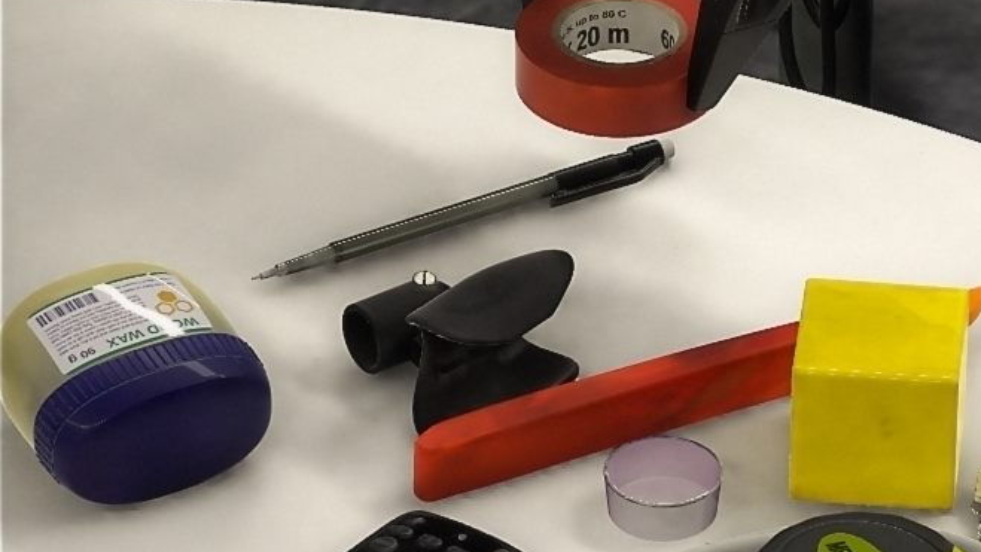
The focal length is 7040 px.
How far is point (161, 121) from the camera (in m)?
2.277
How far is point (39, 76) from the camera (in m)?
2.297
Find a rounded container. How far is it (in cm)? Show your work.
Position in the image: (158, 412)
Opposite edges: (61, 278), (198, 483)
Size in pixels = √((198 - 61)² + (483 - 278)²) = 247 px
Actual size ≈ 7.5 cm
Distance = focal length · actual size / size in pixels = 7040 · 7.5 / 247 = 213.8 cm
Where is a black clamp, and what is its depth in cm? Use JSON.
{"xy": [451, 331], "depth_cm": 211.0}
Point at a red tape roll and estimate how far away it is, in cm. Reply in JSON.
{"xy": [572, 27], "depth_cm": 222.8}
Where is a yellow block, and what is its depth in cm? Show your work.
Position in the image: (880, 420)
Opposite edges: (870, 505), (885, 282)
Size in pixels = √((885 - 870)² + (505 - 282)²) = 224 px
Actual size ≈ 6.8 cm
Distance = focal length · actual size / size in pixels = 7040 · 6.8 / 224 = 213.7 cm
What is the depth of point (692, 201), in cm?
224.9
